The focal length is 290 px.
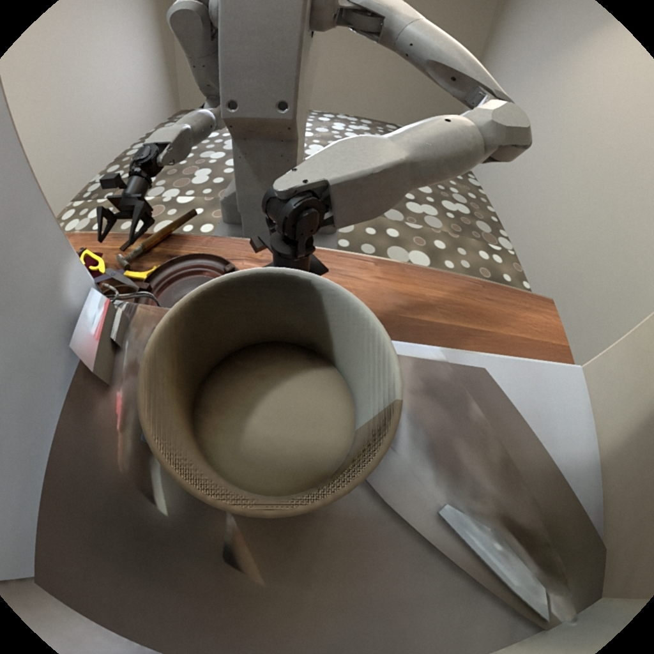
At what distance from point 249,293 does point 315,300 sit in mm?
49

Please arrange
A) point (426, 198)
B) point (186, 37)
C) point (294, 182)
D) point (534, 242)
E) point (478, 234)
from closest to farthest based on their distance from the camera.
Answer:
point (294, 182)
point (186, 37)
point (534, 242)
point (478, 234)
point (426, 198)

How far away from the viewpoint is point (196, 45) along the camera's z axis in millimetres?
447

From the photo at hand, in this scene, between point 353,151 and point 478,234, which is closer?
point 353,151

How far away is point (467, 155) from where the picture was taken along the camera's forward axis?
0.344m

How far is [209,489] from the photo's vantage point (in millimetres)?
134

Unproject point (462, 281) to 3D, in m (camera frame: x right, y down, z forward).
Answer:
(0.366, -0.123, 0.722)

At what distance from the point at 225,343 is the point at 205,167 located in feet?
6.945

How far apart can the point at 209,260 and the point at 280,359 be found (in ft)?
1.340

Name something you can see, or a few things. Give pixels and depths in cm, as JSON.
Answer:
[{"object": "yellow handled scissors", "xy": [114, 273], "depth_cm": 57.1}, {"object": "small carton", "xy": [103, 331], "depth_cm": 24.5}, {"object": "beige pot", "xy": [324, 393], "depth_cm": 24.8}, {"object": "flat grey strip", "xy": [502, 554], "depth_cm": 19.1}, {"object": "hammer", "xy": [164, 230], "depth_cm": 66.5}]

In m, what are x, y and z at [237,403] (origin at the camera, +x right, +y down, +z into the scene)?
(-0.076, 0.065, 0.234)

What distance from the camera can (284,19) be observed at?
1.113ft

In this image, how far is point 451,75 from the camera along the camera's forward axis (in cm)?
38.2

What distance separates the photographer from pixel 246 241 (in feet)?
2.310

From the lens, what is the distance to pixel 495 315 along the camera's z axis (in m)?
0.673

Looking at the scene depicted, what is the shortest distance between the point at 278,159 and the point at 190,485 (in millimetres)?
787

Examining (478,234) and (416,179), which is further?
(478,234)

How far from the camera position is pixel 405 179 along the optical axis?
1.128 ft
